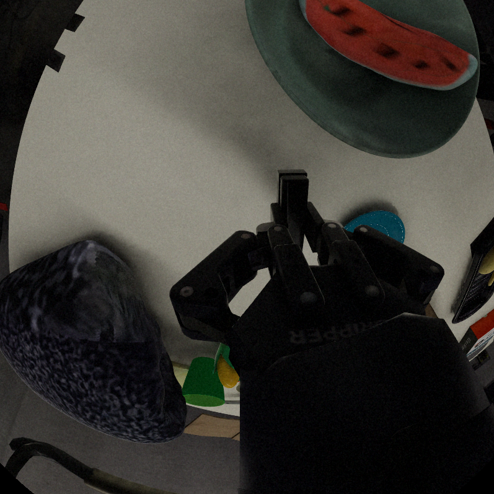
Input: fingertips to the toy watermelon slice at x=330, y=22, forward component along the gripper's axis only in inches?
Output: 0.3 inches.
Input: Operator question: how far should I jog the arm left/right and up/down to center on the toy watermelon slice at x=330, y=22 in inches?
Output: Right by 1.0 inches, then up by 5.8 inches.
